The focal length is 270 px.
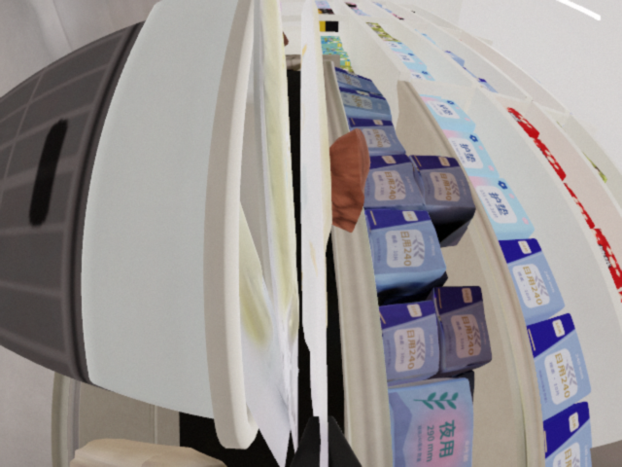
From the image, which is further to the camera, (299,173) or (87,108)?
(299,173)

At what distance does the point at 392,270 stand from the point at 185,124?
12.77 inches

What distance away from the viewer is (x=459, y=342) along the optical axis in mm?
321

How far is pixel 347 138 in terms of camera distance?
133mm

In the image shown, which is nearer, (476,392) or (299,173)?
(476,392)

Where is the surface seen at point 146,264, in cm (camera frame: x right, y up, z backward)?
(-7.4, -1.4, -10.8)

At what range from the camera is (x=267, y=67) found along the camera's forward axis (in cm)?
10.4

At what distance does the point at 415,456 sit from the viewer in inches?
9.10

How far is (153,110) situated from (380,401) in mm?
329

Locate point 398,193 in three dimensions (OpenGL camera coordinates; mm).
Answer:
(151, 69, -451)

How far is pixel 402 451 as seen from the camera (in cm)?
23.6

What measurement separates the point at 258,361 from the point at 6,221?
0.826ft

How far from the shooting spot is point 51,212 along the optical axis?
0.13 metres

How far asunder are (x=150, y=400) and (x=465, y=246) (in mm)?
585

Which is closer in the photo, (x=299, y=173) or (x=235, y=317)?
(x=235, y=317)

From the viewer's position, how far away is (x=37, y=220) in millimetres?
133

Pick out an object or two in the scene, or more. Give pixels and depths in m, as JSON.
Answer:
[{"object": "blue pad pack", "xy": [432, 172], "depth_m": 0.469}, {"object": "thin flat package", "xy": [315, 234], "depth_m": 0.099}]

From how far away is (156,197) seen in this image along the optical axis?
113mm
